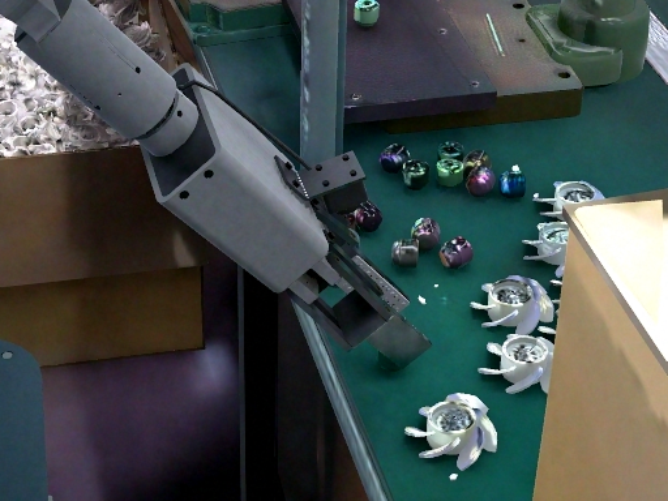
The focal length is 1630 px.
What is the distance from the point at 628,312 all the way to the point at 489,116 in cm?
74.6

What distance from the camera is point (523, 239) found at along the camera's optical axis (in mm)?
1105

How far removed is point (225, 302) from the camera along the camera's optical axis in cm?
225.1

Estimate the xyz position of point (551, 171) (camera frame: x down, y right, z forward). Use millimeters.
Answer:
(-57, 157, 1175)

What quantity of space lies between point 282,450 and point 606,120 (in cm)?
80.6

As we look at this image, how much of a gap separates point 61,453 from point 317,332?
3.424 feet

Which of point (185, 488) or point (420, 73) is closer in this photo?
point (420, 73)

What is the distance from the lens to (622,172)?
117.6 centimetres

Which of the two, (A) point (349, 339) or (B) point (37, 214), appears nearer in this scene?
(A) point (349, 339)

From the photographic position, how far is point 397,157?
1.157m

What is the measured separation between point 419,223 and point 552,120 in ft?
0.650

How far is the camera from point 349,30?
125.9cm

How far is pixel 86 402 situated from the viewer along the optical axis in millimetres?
2075

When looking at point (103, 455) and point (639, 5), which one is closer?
point (639, 5)

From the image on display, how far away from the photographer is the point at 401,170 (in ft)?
3.831

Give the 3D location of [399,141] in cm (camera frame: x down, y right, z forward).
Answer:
(-8.0, 4.9, 120.3)

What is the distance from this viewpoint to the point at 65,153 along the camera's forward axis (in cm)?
194.6
